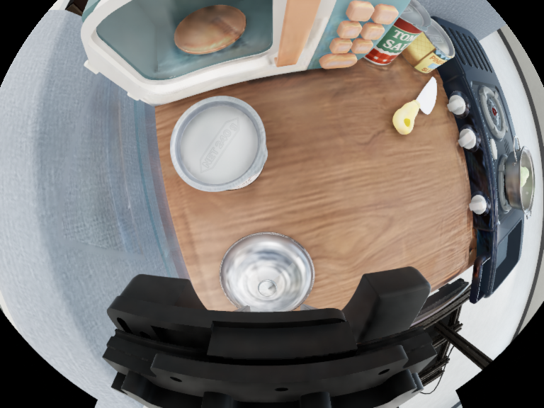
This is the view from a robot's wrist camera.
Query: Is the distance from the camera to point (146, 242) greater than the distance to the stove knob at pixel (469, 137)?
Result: Yes
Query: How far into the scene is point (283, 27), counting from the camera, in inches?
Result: It's roughly 3.6 in from the lens.
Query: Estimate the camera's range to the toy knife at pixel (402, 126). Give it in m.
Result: 0.171 m.
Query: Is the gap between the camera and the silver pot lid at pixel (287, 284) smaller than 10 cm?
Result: No
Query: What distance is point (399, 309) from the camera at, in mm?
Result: I'd estimate 44 mm.
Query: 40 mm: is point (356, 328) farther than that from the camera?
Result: Yes
